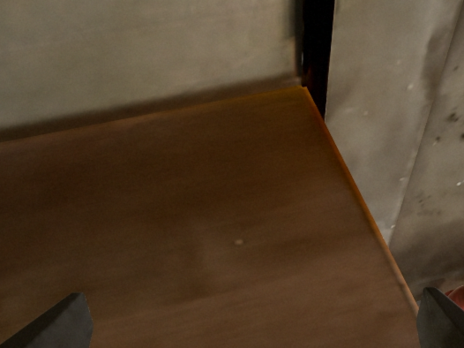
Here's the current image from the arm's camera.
Before grasping the spot at pixel column 312, row 122, should you move the gripper right? Reply YES or NO.
YES
I need the distance from the fingertips to the spot at pixel column 212, row 223.
266 mm in a straight line.
Sideways move to line up with the spot at pixel column 153, row 140, please.
My estimate is 114 mm to the left.
